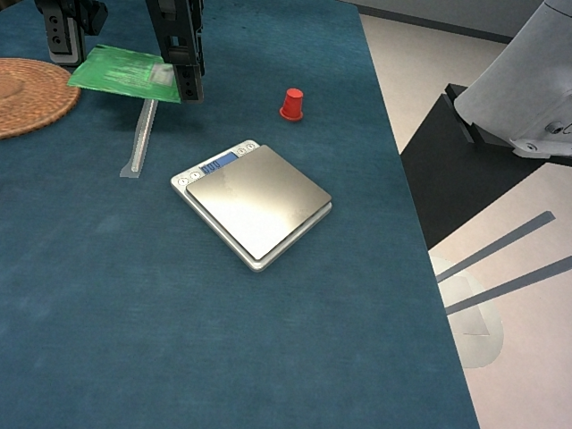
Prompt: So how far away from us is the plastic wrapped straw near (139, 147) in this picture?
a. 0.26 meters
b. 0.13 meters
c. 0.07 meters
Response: a. 0.26 meters

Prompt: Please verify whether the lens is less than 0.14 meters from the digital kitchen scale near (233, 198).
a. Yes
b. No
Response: b. No

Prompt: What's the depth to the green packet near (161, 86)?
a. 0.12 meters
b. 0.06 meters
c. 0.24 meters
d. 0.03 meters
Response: c. 0.24 meters

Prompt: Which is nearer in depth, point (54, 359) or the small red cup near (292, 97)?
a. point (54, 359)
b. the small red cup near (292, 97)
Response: a. point (54, 359)

